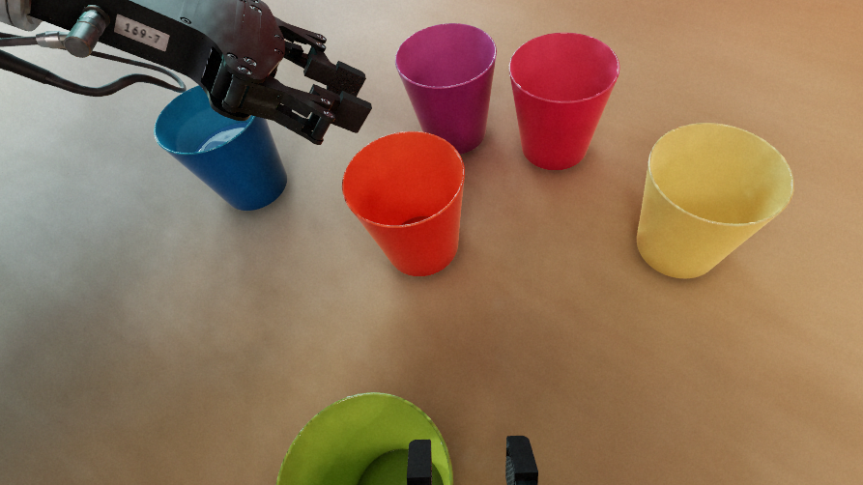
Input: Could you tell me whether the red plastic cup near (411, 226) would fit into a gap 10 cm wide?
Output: yes
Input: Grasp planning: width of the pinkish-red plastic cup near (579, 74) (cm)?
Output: 7.0 cm
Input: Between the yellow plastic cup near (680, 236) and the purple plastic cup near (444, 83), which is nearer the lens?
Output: the yellow plastic cup
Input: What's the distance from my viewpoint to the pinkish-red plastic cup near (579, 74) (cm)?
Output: 36.3 cm
